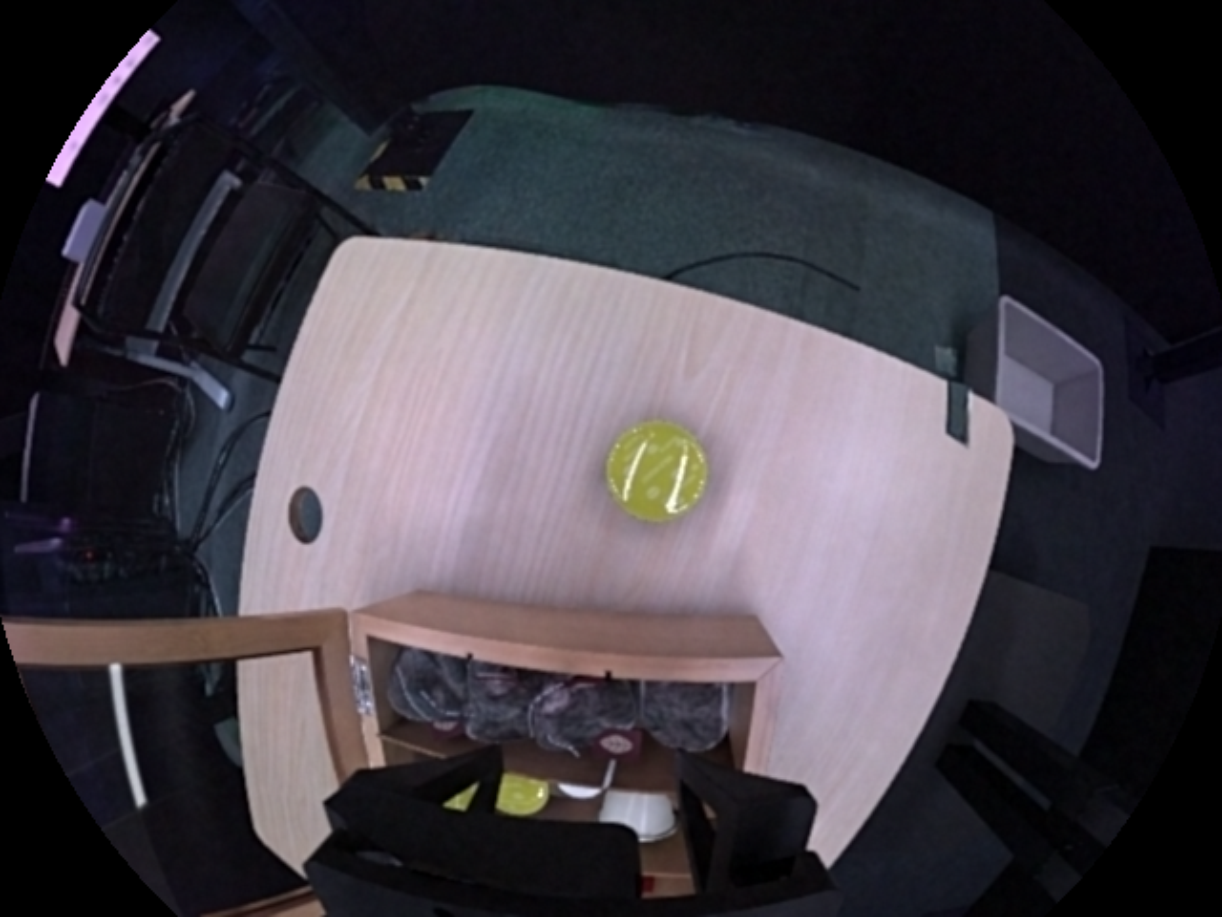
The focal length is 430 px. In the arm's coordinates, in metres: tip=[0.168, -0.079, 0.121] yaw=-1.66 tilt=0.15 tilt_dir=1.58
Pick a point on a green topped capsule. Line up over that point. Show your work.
Green topped capsule: pixel (638, 474)
Going straight down, the gripper lands at: (610, 702)
Offset right in the picture ≈ 0.012 m
Offset up in the picture ≈ 0.116 m
Picture right, in the arm's axes = (cos(yaw), sin(yaw)) = (cos(-1.66), sin(-1.66)) = (-0.089, -0.996)
Picture up, in the arm's axes = (-sin(yaw), cos(yaw)) = (0.996, -0.089)
Move = offset right × picture right + offset up × picture up = 0.012 × (-0.089, -0.996) + 0.116 × (0.996, -0.089) = (0.114, -0.022) m
New position = tip + move = (0.168, -0.079) + (0.114, -0.022) = (0.282, -0.101) m
Distance to move = √(0.114² + (-0.022)²) = 0.116 m
Lined up to begin with (within 0.02 m)? 0.116 ≥ 0.02, so no
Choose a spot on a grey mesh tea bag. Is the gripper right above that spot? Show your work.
Grey mesh tea bag: pixel (587, 719)
Going straight down, the gripper lands at: (610, 702)
Offset right in the picture ≈ -0.013 m
Offset up in the picture ≈ -0.013 m
Picture right, in the arm's axes = (cos(yaw), sin(yaw)) = (cos(-1.66), sin(-1.66)) = (-0.089, -0.996)
Picture up, in the arm's axes = (-sin(yaw), cos(yaw)) = (0.996, -0.089)
Move = offset right × picture right + offset up × picture up = -0.013 × (-0.089, -0.996) + (-0.013) × (0.996, -0.089) = (-0.012, 0.014) m
New position = tip + move = (0.168, -0.079) + (-0.012, 0.014) = (0.156, -0.065) m
Distance to move = √((-0.012)² + 0.014²) = 0.018 m
Lined up (within 0.02 m)? 0.018 < 0.02, so yes
